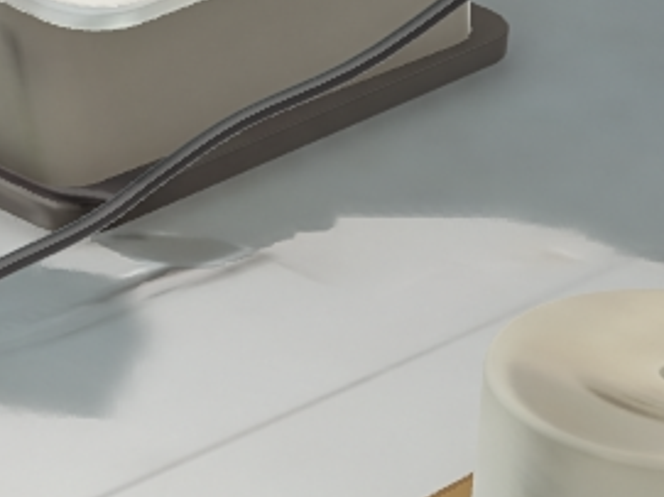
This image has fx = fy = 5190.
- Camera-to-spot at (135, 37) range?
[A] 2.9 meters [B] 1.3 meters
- B
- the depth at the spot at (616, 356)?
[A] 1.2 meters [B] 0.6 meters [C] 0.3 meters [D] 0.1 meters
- A
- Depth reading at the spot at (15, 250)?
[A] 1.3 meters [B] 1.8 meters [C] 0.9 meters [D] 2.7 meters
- A
